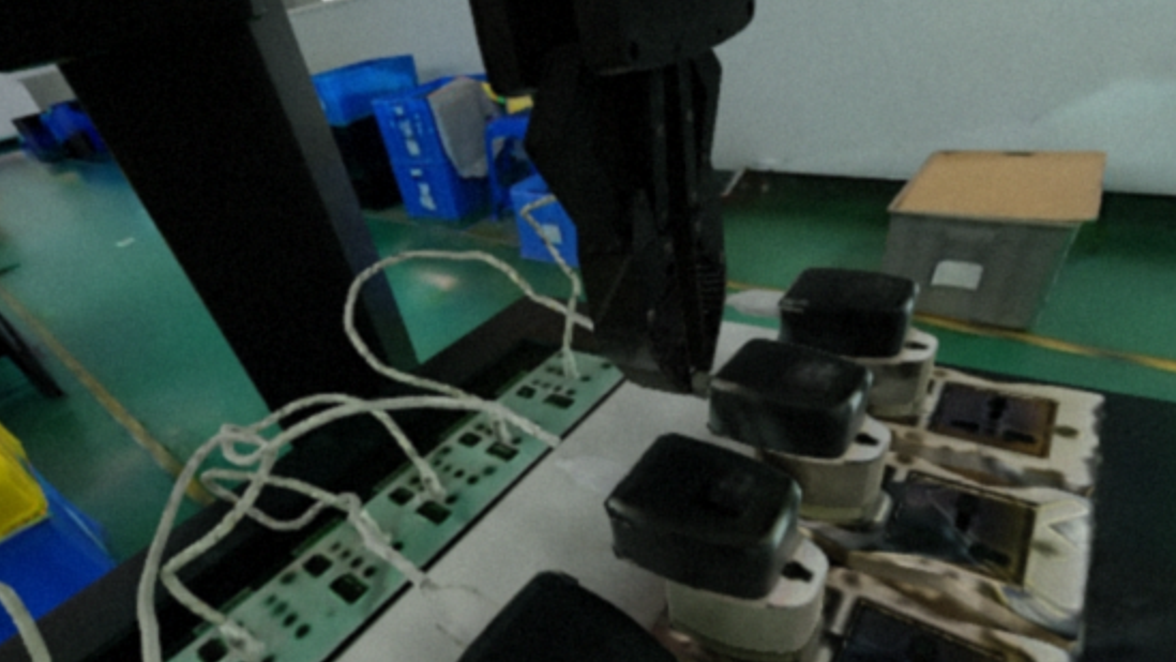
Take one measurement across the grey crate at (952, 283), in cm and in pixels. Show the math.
Real size ≈ 28.9 cm
Edges: (974, 321), (983, 216)
Apparent size = √((983 - 974)² + (321 - 216)²) = 105 px
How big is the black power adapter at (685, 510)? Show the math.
Real size ≈ 5.6 cm
Edges: (613, 488), (794, 543)
Apparent size = √((794 - 613)² + (543 - 488)²) = 189 px
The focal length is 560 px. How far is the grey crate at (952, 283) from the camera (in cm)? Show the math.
Distance = focal length · real size / apparent size = 560 · 28.9 / 105 = 154.1 cm
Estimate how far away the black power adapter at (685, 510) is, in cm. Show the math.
Distance = focal length · real size / apparent size = 560 · 5.6 / 189 = 16.6 cm
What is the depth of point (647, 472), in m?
0.18
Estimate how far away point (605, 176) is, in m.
0.17
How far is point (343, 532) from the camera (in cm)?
27.2
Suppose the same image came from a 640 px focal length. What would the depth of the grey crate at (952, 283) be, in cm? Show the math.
Distance = focal length · real size / apparent size = 640 · 28.9 / 105 = 176.2 cm
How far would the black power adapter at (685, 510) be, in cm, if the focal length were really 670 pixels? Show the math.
Distance = focal length · real size / apparent size = 670 · 5.6 / 189 = 19.9 cm
